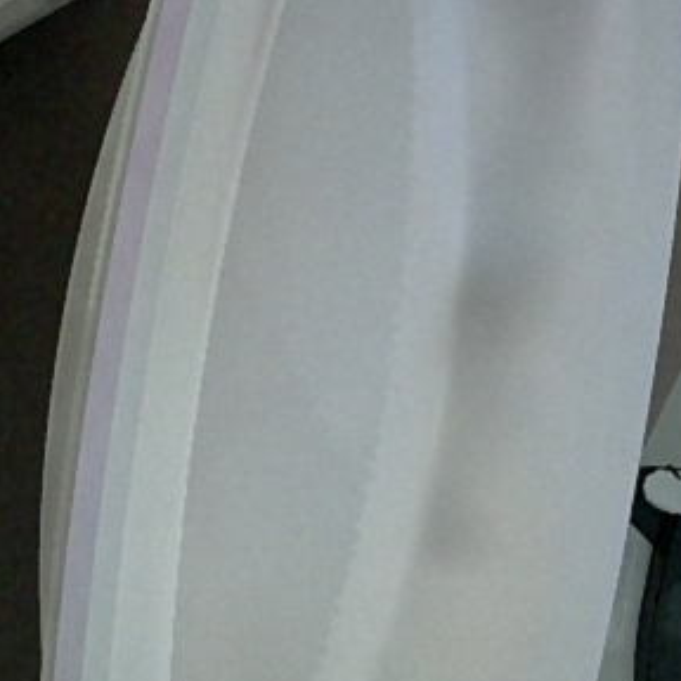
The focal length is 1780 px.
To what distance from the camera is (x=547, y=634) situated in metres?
0.284

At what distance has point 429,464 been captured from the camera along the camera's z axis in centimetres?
26.6

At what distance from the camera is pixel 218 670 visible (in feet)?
0.618

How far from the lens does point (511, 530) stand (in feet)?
0.918

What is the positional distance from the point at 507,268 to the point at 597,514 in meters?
0.049

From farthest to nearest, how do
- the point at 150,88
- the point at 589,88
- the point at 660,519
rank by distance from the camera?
the point at 660,519
the point at 589,88
the point at 150,88

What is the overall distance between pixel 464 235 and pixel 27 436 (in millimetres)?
71

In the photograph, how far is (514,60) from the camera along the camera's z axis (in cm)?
25.9

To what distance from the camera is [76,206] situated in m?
0.266

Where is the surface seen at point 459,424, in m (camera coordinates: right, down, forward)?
(0.018, 0.013, 0.274)

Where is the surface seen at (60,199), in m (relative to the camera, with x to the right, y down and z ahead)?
(-0.041, -0.021, 0.261)

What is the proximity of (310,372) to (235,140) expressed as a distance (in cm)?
8.5

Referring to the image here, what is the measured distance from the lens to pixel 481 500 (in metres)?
0.277

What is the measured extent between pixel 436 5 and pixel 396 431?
0.057m

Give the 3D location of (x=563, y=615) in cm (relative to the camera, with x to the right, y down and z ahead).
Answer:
(3.6, 4.4, 28.9)

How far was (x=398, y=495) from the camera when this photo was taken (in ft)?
0.818

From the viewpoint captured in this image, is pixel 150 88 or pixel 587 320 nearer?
pixel 150 88

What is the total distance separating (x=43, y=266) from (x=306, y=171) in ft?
0.260

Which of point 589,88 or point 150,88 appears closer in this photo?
point 150,88

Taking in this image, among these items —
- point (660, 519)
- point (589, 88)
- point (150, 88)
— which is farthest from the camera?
point (660, 519)

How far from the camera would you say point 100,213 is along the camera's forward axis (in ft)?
0.475

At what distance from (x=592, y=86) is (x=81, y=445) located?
0.604ft
